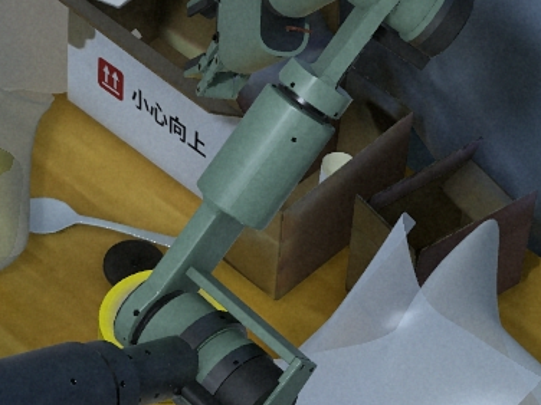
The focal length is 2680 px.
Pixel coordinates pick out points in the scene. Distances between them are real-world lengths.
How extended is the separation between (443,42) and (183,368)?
11.97 inches

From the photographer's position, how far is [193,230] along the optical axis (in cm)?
197.5

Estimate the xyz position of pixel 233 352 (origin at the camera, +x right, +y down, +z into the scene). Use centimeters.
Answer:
(-2.7, 10.9, 194.5)

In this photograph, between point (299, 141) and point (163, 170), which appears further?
point (163, 170)

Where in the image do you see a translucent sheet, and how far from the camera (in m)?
(394, 366), 2.168 m

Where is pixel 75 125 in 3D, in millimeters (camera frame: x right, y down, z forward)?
(-183, -72, 2514)

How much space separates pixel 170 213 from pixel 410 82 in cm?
25.1

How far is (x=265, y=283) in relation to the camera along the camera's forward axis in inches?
93.62

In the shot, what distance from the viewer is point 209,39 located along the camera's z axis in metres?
2.534

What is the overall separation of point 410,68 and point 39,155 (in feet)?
1.186

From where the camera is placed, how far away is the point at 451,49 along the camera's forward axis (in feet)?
7.536

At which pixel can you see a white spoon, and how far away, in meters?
[41,221], 2.428 meters

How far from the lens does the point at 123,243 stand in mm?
2405

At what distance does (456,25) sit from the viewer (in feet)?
6.398

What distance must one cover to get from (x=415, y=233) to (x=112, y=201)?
0.279 metres

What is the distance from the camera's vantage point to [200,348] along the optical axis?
1950mm

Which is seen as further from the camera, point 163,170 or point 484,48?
point 163,170

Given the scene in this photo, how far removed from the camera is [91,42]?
244.2 centimetres

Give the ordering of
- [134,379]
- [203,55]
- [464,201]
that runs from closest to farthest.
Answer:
[134,379] → [203,55] → [464,201]
